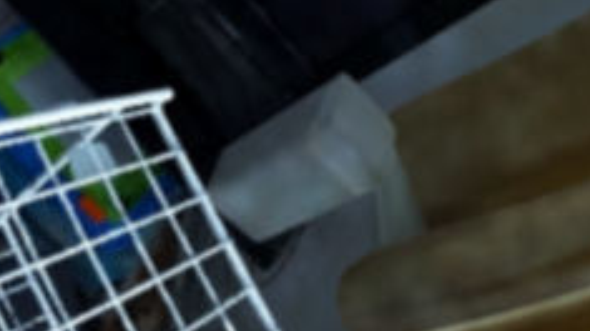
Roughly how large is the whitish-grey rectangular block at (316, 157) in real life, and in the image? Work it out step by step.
Physical span ≈ 22.0 cm
Edges: (226, 215), (384, 115)
Apparent span = √((384 − 226)² + (215 − 115)²) = 187 px
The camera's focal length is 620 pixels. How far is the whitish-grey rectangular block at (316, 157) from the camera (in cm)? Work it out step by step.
Distance = focal length × physical span / apparent span = 620 × 22.0 / 187 = 72.9 cm
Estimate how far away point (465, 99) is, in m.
0.669
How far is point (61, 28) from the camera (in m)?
0.696
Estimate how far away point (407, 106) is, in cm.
72.0
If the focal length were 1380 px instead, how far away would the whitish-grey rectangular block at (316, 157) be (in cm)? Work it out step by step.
Distance = focal length × physical span / apparent span = 1380 × 22.0 / 187 = 162.4 cm
